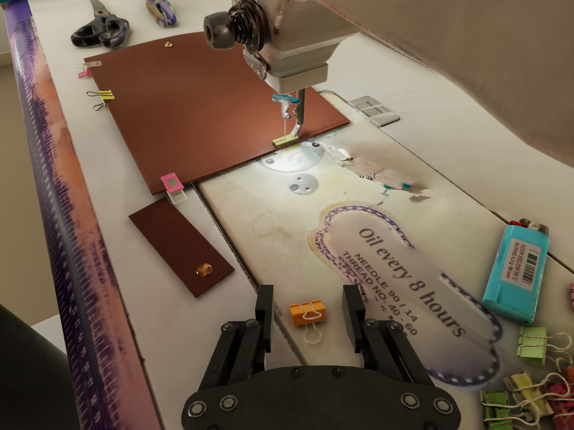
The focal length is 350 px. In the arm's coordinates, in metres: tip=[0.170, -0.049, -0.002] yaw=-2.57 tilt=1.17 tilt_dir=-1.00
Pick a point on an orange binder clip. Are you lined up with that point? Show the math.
Orange binder clip: at (300, 314)
Spot straight below the gripper: (307, 313)
Offset right in the image: about -0.004 m
Offset up in the image: about -0.001 m
Image right, in the arm's axes = (cos(yaw), sin(yaw)) = (cos(-2.57), sin(-2.57)) = (-0.841, -0.541)
Image up, in the arm's axes = (-sin(yaw), cos(yaw)) = (0.541, -0.841)
Move = offset right * image right + offset up * image up = -0.004 * (-0.841, -0.541) + (-0.001) * (0.541, -0.841) = (0.003, 0.003) m
Goal = tip + move = (0.170, -0.049) + (0.003, 0.003) = (0.173, -0.046) m
Distance to move = sqrt(0.003^2 + 0.003^2) = 0.004 m
Lined up (within 0.02 m)? 0.004 < 0.02, so yes
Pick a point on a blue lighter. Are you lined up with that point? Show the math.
Blue lighter: at (521, 261)
Spot straight below the gripper: (307, 313)
Offset right in the image: about 0.134 m
Offset up in the image: about 0.034 m
Image right, in the arm's axes = (cos(yaw), sin(yaw)) = (cos(-2.57), sin(-2.57)) = (-0.841, -0.541)
Image up, in the arm's axes = (-sin(yaw), cos(yaw)) = (0.541, -0.841)
Move = offset right * image right + offset up * image up = 0.134 * (-0.841, -0.541) + 0.034 * (0.541, -0.841) = (-0.094, -0.101) m
Goal = tip + move = (0.170, -0.049) + (-0.094, -0.101) = (0.076, -0.150) m
Distance to move = sqrt((-0.094)^2 + (-0.101)^2) = 0.138 m
Lined up (within 0.02 m)? 0.138 >= 0.02, so no
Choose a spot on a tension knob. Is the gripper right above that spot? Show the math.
Tension knob: at (217, 27)
Spot straight below the gripper: (307, 313)
Offset right in the image: about -0.047 m
Offset up in the image: about 0.095 m
Image right, in the arm's axes = (cos(yaw), sin(yaw)) = (cos(-2.57), sin(-2.57)) = (-0.841, -0.541)
Image up, in the arm's axes = (-sin(yaw), cos(yaw)) = (0.541, -0.841)
Move = offset right * image right + offset up * image up = -0.047 * (-0.841, -0.541) + 0.095 * (0.541, -0.841) = (0.091, -0.054) m
Goal = tip + move = (0.170, -0.049) + (0.091, -0.054) = (0.261, -0.103) m
Distance to move = sqrt(0.091^2 + (-0.054)^2) = 0.106 m
Lined up (within 0.02 m)? 0.106 >= 0.02, so no
